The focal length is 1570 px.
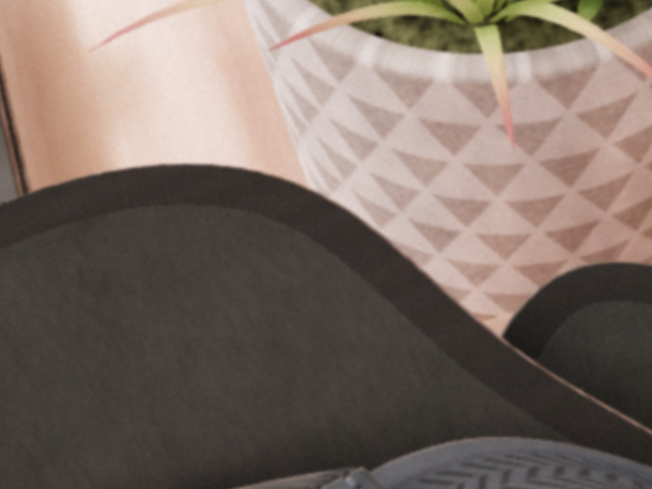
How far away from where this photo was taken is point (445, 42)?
0.324 meters

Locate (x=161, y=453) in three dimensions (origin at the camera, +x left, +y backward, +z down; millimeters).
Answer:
(21, -202, 27)

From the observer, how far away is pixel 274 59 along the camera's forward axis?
0.361 m

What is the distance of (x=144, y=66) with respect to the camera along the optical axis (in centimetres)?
47.9

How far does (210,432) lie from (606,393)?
65 mm

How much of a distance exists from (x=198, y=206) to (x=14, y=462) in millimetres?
42

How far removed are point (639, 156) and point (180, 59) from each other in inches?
6.82

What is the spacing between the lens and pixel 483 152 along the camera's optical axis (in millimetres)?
341

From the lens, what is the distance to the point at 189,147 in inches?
18.26

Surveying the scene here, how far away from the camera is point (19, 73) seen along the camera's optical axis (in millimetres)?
485

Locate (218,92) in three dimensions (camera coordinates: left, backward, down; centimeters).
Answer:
(3.2, -47.1, -4.6)

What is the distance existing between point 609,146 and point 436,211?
0.048 meters

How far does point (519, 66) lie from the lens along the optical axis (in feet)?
1.028

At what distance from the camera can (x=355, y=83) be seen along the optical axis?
1.088 ft

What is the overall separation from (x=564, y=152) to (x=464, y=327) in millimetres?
140

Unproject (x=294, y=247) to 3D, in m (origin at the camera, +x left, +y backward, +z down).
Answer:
(0.004, -0.214, 0.000)

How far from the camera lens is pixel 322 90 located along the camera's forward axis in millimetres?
346
